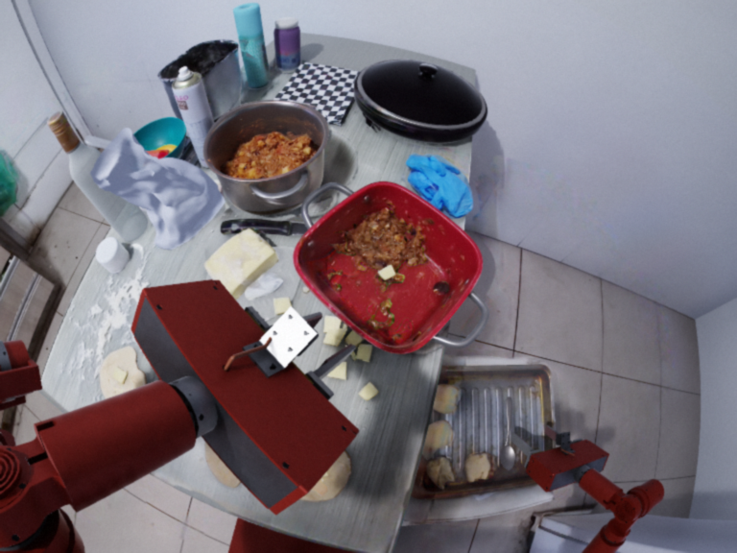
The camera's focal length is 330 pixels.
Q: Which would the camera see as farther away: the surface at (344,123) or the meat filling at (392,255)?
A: the surface at (344,123)
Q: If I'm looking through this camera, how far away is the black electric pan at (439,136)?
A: 71.2 cm
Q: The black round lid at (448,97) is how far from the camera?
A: 71.1 cm
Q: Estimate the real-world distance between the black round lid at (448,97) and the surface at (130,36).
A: 164.8 cm
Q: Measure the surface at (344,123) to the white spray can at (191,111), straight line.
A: 38.2 cm
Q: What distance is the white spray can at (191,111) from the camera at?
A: 51.2 cm
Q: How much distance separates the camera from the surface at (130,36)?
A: 102.8 cm
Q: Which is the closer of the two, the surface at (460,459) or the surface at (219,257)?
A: the surface at (219,257)
